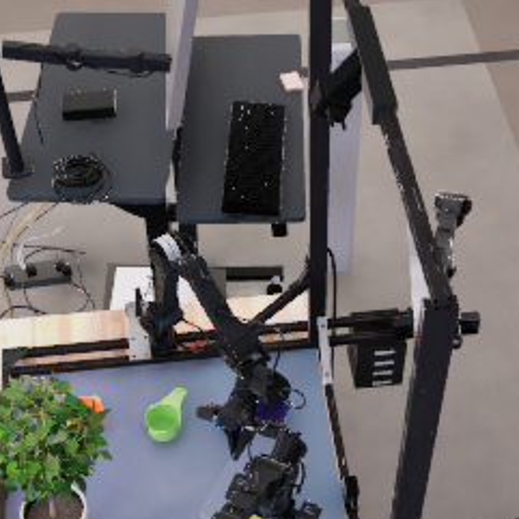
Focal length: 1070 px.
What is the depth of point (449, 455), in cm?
338.2
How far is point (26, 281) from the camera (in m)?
3.83
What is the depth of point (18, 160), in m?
2.68
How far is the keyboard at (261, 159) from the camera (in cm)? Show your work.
True span ≈ 14.7 cm
Edge pixels: (226, 156), (281, 161)
Span in pixels = √((281 - 226)² + (161 - 156)²) = 55 px
Distance = focal length · true span / span in pixels = 1070 · 14.7 / 55 = 286.0 cm
